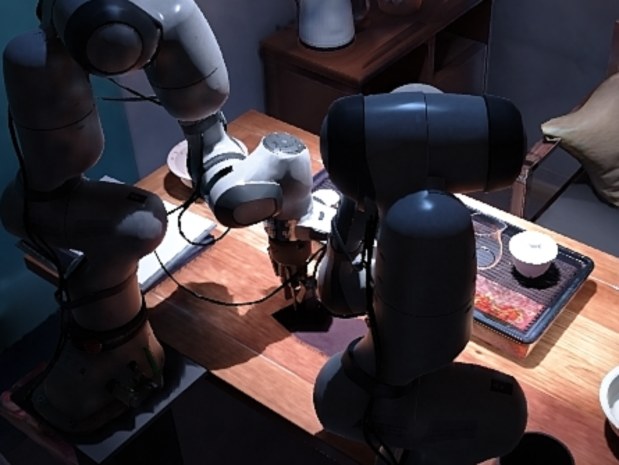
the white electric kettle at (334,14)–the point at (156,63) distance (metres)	1.2
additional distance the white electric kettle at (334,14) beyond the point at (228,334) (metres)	0.7
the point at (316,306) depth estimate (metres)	1.7
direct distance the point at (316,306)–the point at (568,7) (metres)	1.4
